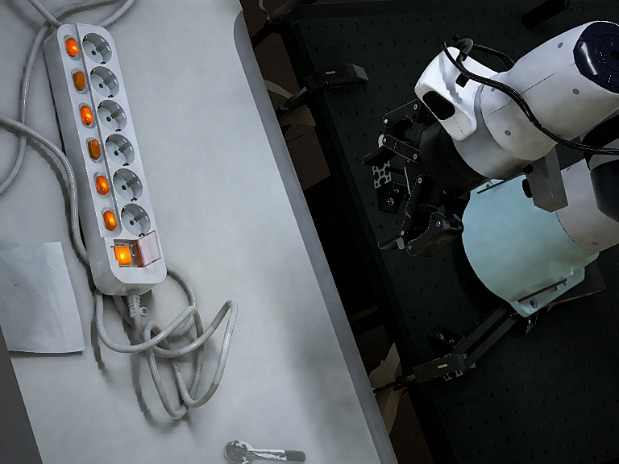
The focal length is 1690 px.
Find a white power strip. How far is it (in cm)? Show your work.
Location: (88, 64)
Edge pixels: (74, 24), (135, 301)
Size in pixels = sqrt((135 - 74)**2 + (301 - 24)**2) = 284 px
Actual size ~ 32.4 cm
Depth = focal length * actual size / size in pixels = 1690 * 32.4 / 284 = 192.8 cm
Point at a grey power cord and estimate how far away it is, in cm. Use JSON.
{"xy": [145, 339], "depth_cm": 177.1}
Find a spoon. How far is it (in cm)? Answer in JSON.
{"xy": [234, 454], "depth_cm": 185.5}
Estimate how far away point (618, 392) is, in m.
2.296
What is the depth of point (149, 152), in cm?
193.5
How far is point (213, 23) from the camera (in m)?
2.079
